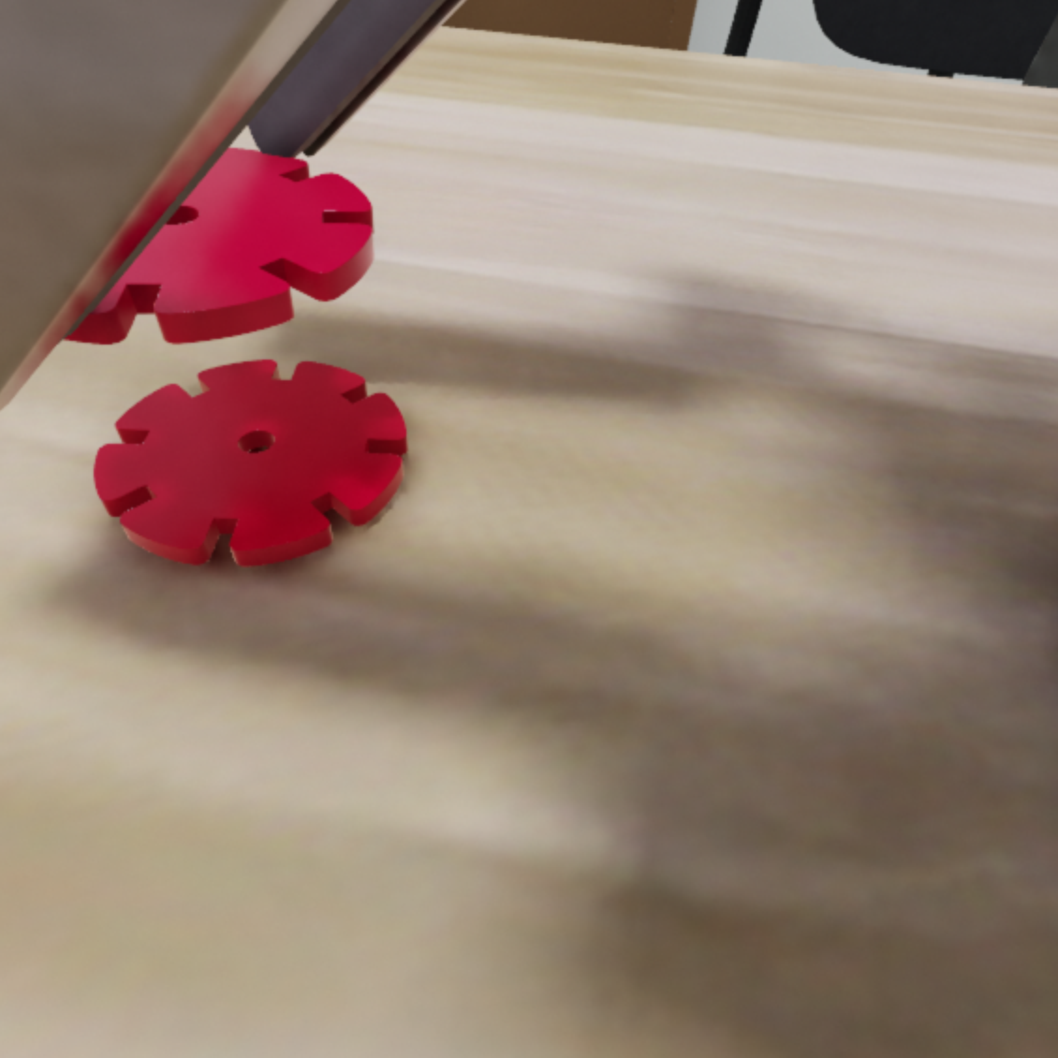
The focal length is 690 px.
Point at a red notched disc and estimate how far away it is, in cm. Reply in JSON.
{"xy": [311, 422], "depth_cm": 7.7}
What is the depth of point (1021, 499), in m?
0.078
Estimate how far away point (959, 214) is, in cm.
13.3
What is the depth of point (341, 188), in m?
0.062
